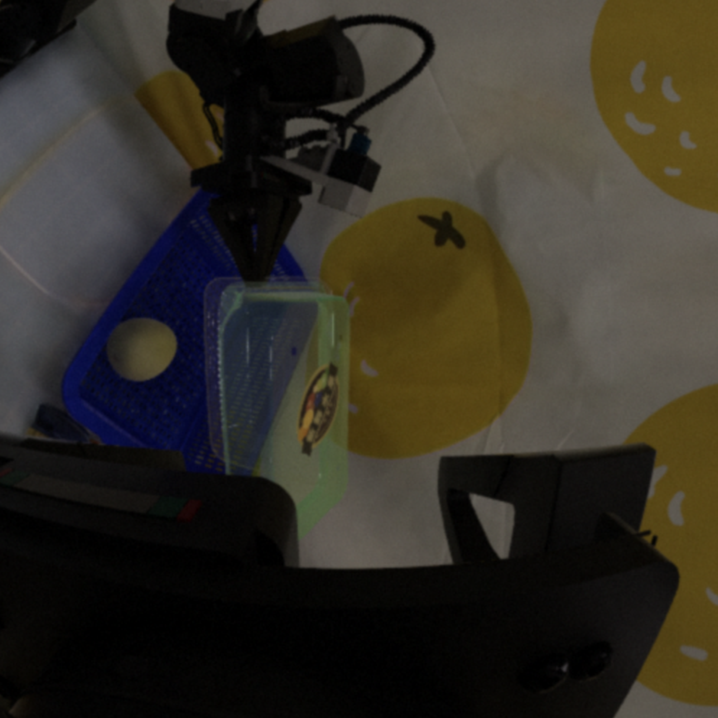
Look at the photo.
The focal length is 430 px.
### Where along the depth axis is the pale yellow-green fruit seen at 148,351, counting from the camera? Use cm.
roughly 41.8 cm

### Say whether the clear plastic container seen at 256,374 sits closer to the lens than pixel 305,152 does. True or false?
true

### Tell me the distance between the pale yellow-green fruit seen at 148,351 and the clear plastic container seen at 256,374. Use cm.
roughly 26.1 cm

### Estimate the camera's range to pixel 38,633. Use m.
roughly 0.036 m

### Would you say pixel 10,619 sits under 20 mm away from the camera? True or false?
false

